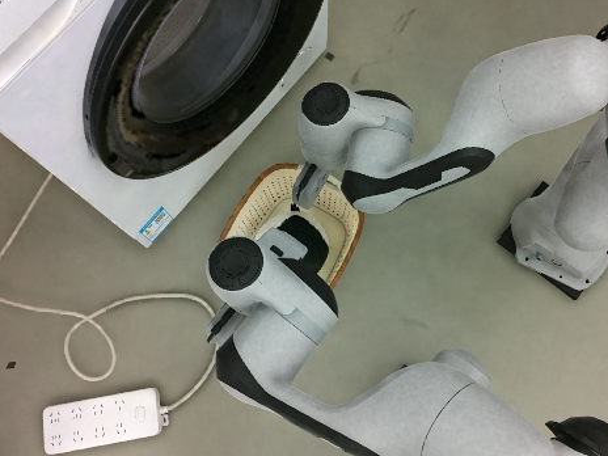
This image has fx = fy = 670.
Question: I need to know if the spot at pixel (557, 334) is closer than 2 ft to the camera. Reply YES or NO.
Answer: NO.

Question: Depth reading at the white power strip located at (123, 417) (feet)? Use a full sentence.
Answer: The white power strip located at (123, 417) appears at a camera distance of 4.4 ft.

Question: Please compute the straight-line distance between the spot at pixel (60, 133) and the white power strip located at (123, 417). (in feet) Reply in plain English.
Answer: Straight-line distance, the spot at pixel (60, 133) to the white power strip located at (123, 417): 2.2 ft.

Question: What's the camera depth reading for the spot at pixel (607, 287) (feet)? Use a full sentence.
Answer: The camera depth at the spot at pixel (607, 287) is 4.5 ft.

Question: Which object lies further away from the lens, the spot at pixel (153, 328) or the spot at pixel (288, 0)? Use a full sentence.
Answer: Of the pair the spot at pixel (153, 328) and the spot at pixel (288, 0), the one farther out is the spot at pixel (153, 328).

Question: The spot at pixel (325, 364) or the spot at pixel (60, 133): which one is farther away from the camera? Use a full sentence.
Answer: Checking the spot at pixel (325, 364) against the spot at pixel (60, 133), the farther from the camera turns out to be the spot at pixel (325, 364).

